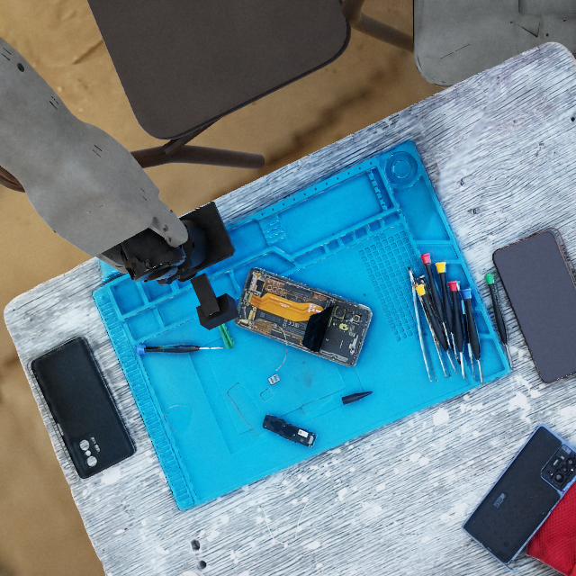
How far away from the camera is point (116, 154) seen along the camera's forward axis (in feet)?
6.60

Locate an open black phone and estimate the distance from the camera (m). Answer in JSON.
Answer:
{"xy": [267, 309], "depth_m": 2.268}

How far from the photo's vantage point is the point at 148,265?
2032 millimetres

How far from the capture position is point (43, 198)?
1982 millimetres

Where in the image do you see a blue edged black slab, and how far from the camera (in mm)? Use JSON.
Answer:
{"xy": [535, 467], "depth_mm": 2178}

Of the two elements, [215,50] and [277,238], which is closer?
[277,238]

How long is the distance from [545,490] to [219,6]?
837 mm

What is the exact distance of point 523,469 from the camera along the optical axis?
7.166 ft

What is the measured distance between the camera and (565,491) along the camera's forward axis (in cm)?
216.0

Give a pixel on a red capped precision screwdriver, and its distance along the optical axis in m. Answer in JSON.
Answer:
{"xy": [455, 296], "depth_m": 2.193}

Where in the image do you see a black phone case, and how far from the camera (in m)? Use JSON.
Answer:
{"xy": [101, 415], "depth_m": 2.354}

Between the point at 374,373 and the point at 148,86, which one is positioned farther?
the point at 148,86

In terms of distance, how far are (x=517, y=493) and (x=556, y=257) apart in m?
0.28

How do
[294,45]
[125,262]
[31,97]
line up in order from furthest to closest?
1. [294,45]
2. [125,262]
3. [31,97]

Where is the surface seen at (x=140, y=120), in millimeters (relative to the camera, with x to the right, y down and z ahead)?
(-208, -237, 2586)

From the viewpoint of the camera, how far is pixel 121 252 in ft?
6.84

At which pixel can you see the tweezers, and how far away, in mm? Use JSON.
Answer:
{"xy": [411, 275], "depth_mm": 2214}

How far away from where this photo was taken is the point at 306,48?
2509 mm

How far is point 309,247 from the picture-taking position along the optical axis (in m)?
2.25

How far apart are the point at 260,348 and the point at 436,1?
659 mm

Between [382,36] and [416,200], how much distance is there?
538mm

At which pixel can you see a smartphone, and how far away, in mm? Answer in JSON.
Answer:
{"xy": [529, 279], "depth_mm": 2171}

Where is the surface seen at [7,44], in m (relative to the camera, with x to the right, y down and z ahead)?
(-0.294, -0.255, 1.922)
